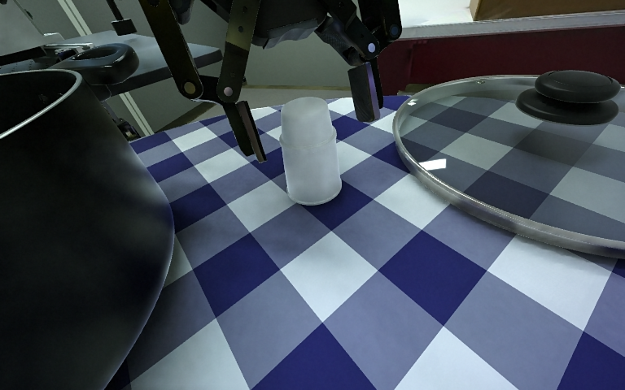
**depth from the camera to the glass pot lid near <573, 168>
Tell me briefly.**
I'd say 0.149 m.

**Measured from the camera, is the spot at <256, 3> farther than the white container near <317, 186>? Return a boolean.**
False

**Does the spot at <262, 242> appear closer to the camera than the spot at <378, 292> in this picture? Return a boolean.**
False

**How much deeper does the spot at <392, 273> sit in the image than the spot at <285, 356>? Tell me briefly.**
That's about 0.024 m.

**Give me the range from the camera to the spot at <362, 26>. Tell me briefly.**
0.146 m.

